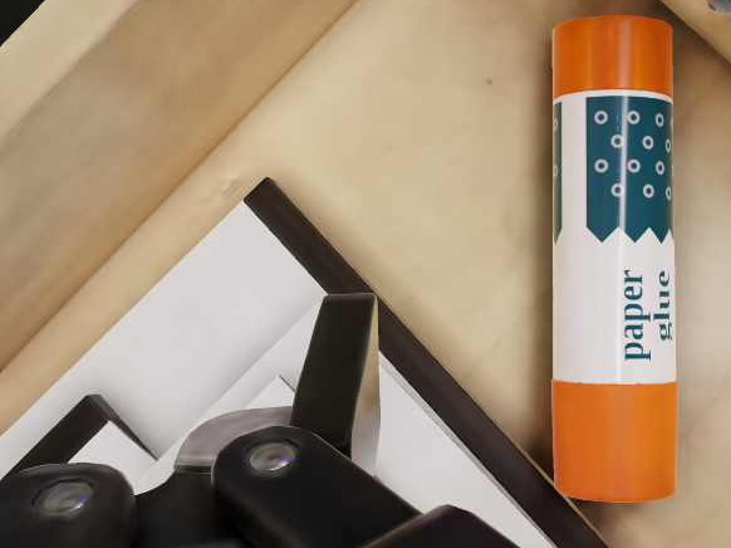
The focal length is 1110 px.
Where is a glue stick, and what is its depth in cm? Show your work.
Pixel: (612, 128)
Endpoints: (614, 15), (614, 384)
Apparent size = 384 − 15 = 369 px
True size ≈ 7.8 cm
Depth = focal length × true size / apparent size = 1110 × 7.8 / 369 = 23.5 cm
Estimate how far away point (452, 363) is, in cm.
26.1
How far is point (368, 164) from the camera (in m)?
0.267
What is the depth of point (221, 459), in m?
0.108
